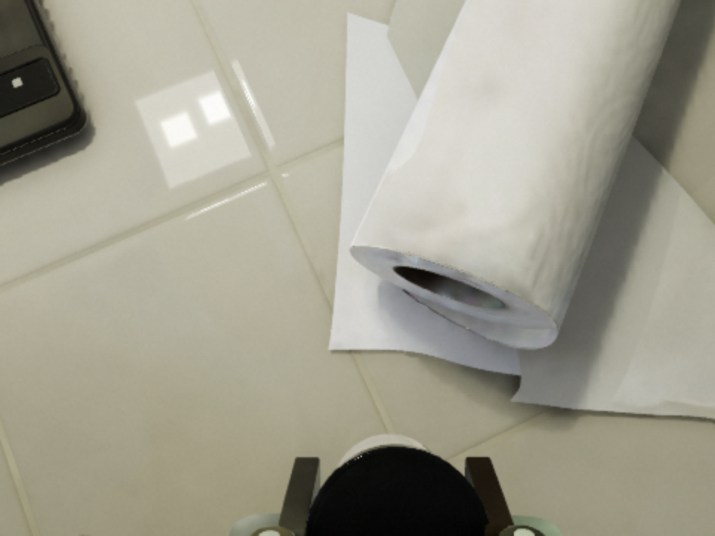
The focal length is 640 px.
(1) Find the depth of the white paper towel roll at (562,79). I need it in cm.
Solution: 22.4 cm
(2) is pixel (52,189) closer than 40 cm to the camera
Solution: yes
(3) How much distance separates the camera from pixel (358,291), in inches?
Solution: 11.4 in
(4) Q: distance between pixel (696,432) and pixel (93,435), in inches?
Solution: 10.3 in
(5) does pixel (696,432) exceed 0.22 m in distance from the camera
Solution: yes
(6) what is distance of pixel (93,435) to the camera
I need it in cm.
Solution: 28.1 cm
